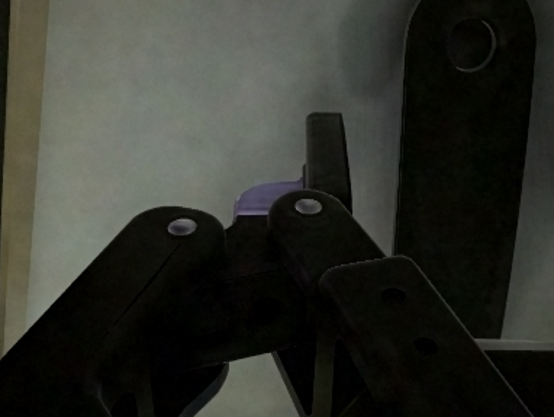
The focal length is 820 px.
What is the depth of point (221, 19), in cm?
16.2
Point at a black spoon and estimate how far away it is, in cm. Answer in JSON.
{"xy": [476, 121], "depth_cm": 15.9}
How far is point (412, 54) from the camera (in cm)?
15.5
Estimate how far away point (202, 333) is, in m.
0.117
